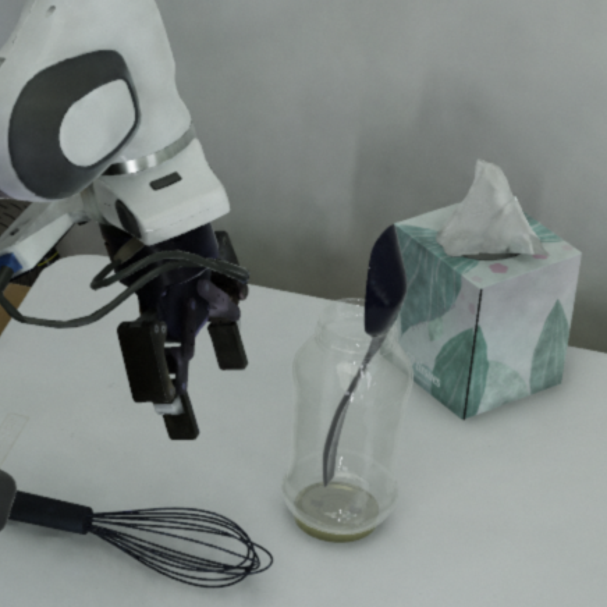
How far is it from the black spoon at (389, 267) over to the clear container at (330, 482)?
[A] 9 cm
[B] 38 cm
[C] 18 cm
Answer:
C
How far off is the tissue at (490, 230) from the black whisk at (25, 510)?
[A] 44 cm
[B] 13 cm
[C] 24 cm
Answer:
A
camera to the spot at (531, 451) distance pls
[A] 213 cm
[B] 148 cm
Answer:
A
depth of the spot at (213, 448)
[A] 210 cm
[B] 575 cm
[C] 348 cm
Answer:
A
